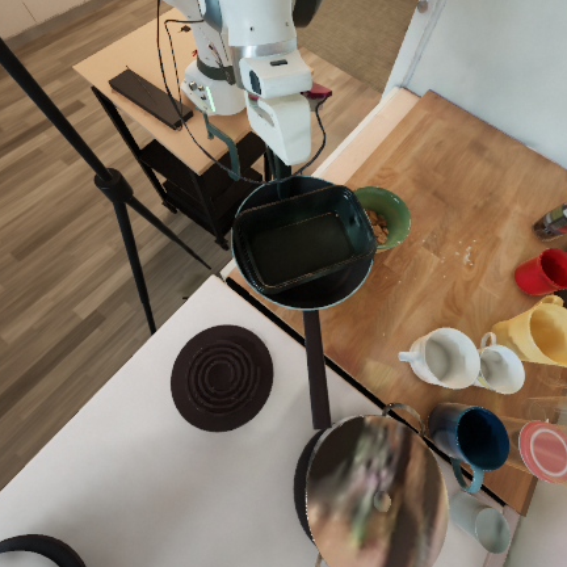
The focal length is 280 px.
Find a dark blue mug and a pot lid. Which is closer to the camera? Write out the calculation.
Dark blue mug: pixel (463, 439), depth ≈ 52.2 cm
Pot lid: pixel (390, 491), depth ≈ 40.8 cm
Comparison: 40.8 < 52.2
Closer: pot lid
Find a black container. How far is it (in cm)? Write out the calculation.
Position in the image: (298, 252)
Edge pixels: (240, 259), (366, 213)
Span in the image = √((366 − 240)² + (259 − 213)²) = 134 px
Actual span ≈ 22.3 cm
Distance = focal length × actual span ÷ span in the image = 280 × 22.3 ÷ 134 = 46.6 cm
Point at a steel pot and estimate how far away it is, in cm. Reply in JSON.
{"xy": [319, 559], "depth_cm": 39.1}
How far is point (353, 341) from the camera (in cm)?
57.4
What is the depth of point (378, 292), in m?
0.617
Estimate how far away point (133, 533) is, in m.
0.444
